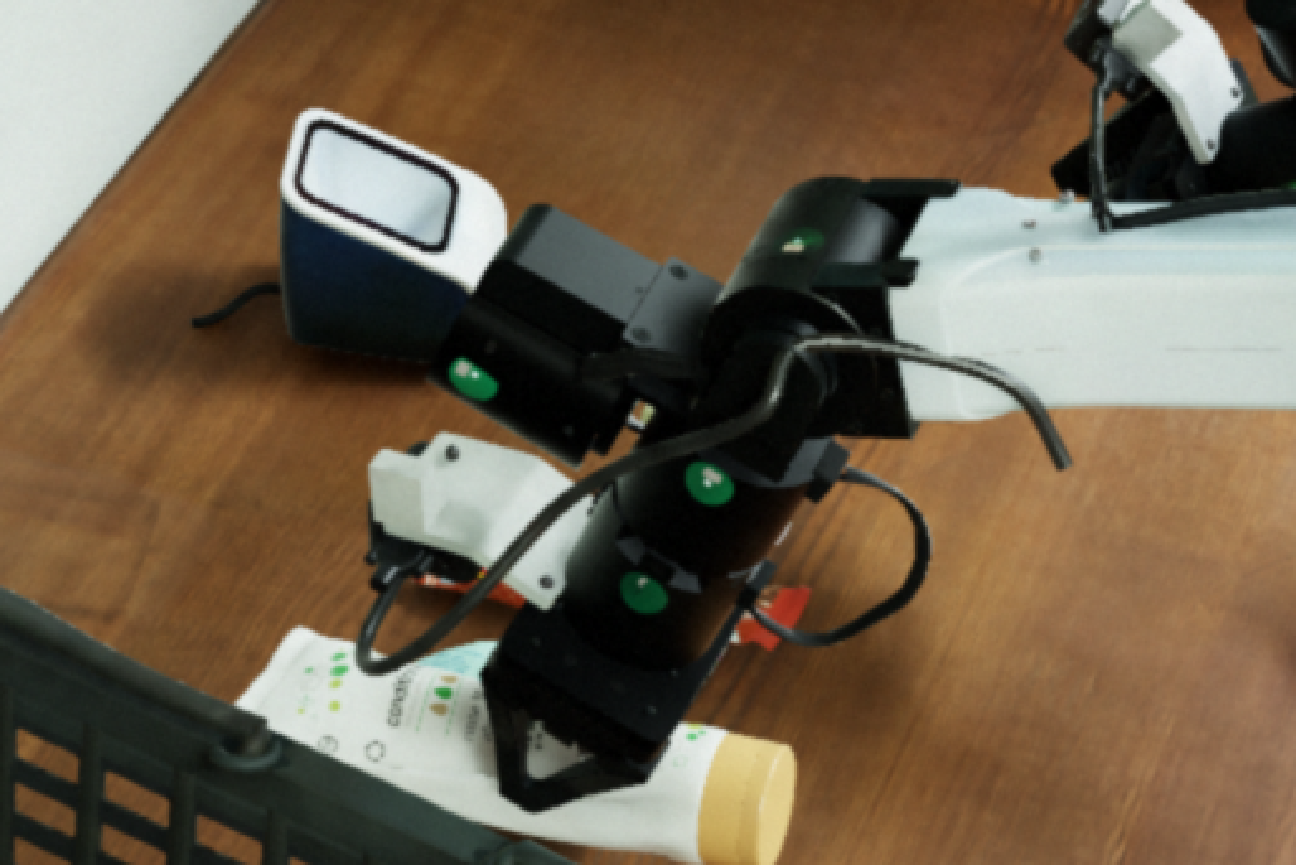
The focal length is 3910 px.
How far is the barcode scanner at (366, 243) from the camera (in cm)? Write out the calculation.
Actual size ≈ 11.0 cm
Edges: (314, 345), (417, 148)
Size in the image = √((417 - 314)² + (345 - 148)²) = 222 px
Distance from the camera = focal length · actual size / size in the image = 3910 · 11.0 / 222 = 193.7 cm
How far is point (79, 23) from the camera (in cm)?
188.1
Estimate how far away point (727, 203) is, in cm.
200.7
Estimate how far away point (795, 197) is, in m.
1.24
